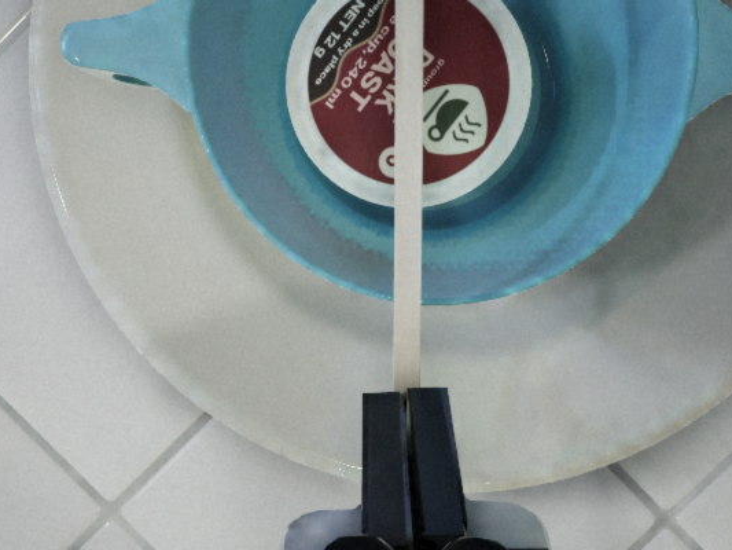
| pixel (286,19) distance from lens | 20.0 centimetres |
| the thin stick located at (405,367) depth | 15.1 centimetres |
| pixel (326,428) depth (from camera) | 21.2 centimetres |
| depth difference (pixel (158,242) farther than pixel (273,194)) | 3.6 centimetres |
| range the thin stick located at (405,367) to pixel (15,510) | 14.9 centimetres |
| direct distance pixel (158,242)–pixel (286,19) | 6.4 centimetres |
| nearest pick (pixel (15,510), pixel (278,217)) | Pixel (278,217) |
| depth at pixel (615,194) | 16.6 centimetres |
